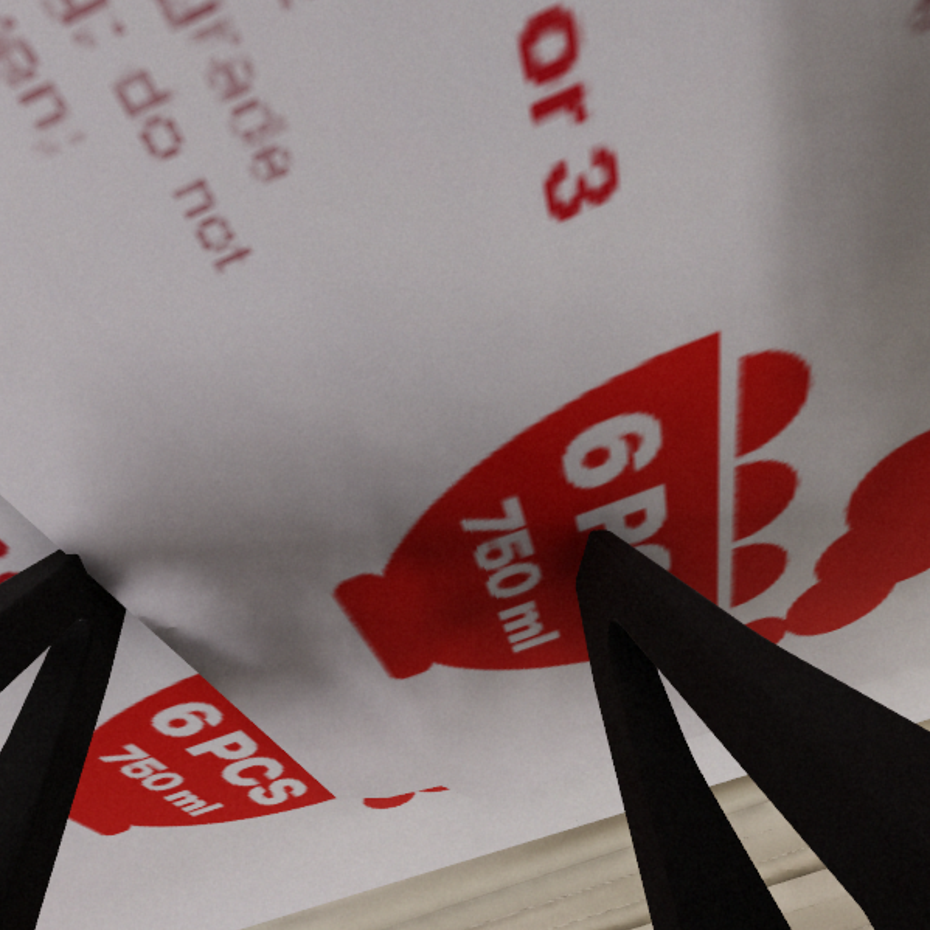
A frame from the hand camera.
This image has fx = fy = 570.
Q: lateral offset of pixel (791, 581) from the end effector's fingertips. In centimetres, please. right 9 cm
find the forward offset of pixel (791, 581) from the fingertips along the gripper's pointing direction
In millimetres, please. around 9 mm
